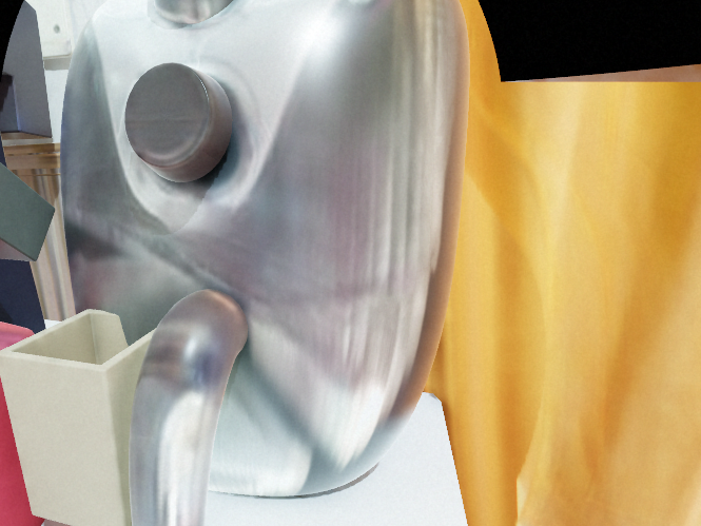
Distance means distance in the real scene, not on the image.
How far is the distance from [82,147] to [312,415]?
18.6cm

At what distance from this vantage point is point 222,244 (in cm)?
21.5

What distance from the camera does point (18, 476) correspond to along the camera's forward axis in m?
0.210

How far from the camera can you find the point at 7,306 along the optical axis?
39.6 centimetres

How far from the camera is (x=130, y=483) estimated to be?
0.180 meters

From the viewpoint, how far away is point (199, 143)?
193mm

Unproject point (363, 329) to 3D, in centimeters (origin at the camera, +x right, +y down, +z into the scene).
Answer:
(0.3, 3.5, 23.3)

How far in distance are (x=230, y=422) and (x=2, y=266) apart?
1.050 ft

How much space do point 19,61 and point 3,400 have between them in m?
0.345

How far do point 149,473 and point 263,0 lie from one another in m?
0.211

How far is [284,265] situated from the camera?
217 mm

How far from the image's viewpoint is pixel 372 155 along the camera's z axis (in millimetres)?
226

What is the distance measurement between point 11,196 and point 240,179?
0.143 metres

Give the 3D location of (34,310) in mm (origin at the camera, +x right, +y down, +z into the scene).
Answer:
(-338, 48, 433)

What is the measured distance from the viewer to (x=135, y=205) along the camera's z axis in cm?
21.9

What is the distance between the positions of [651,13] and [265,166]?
204mm

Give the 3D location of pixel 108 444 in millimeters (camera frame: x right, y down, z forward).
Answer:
(-108, 80, 177)

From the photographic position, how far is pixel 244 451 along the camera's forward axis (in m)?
0.254
